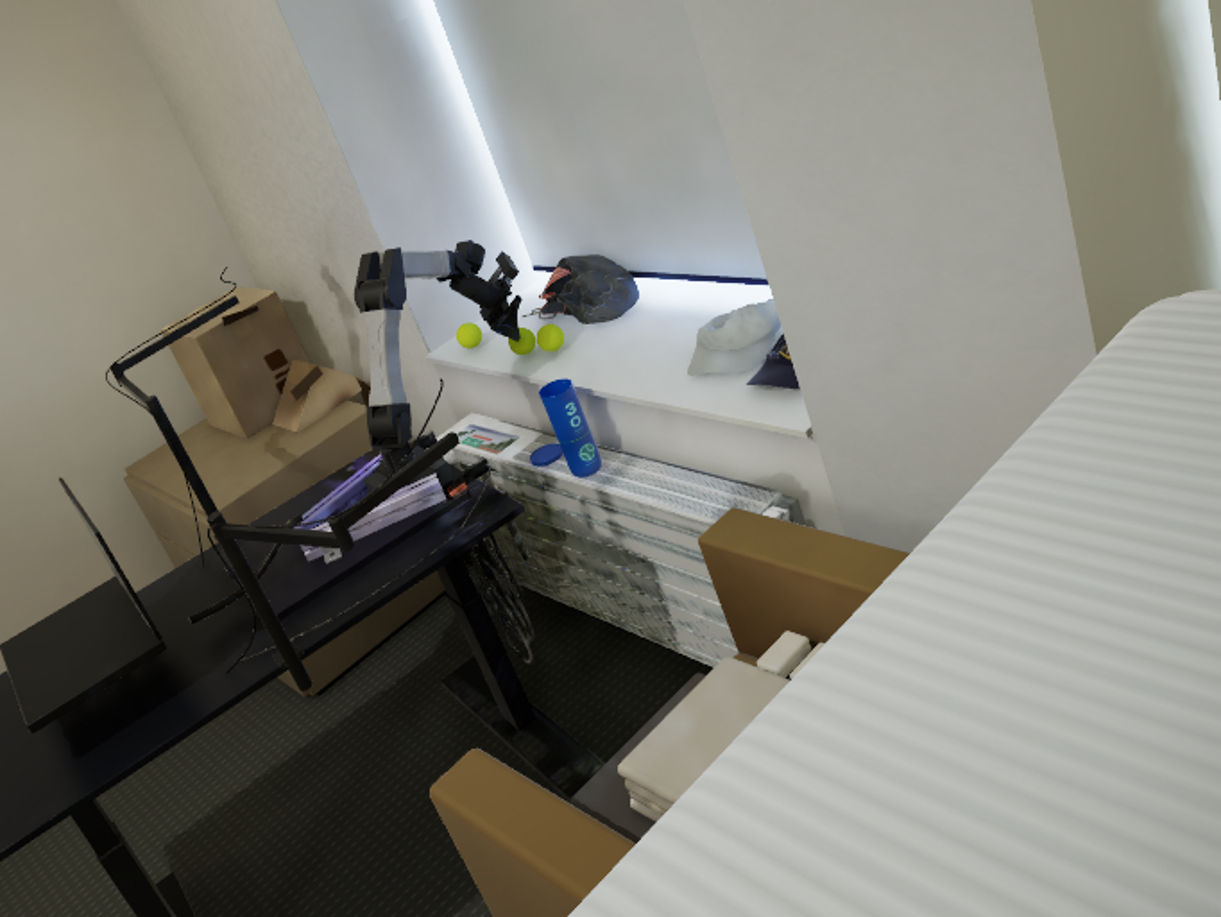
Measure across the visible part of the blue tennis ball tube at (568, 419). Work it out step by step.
Actual size ≈ 21.6 cm
Endpoints: (553, 381), (590, 475)
Size in pixels = √((590 - 553)² + (475 - 381)²) = 101 px
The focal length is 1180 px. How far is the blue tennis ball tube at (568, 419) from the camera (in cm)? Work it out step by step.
Depth = focal length · actual size / size in pixels = 1180 · 21.6 / 101 = 252.4 cm
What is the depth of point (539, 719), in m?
2.68
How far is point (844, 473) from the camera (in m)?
2.08
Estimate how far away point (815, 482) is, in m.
2.15
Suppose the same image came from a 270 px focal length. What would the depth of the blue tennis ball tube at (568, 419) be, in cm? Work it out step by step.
Depth = focal length · actual size / size in pixels = 270 · 21.6 / 101 = 57.7 cm
